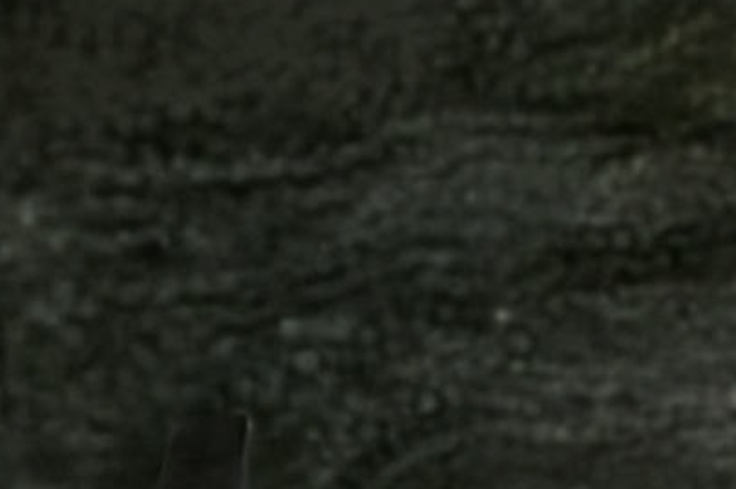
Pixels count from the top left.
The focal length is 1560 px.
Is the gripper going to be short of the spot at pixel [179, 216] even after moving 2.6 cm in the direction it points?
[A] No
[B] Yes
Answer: B
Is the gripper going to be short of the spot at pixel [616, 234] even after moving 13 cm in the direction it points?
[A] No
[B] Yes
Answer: A
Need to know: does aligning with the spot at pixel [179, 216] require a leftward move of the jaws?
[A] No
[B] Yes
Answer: B
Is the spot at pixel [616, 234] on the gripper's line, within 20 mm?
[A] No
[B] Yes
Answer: B
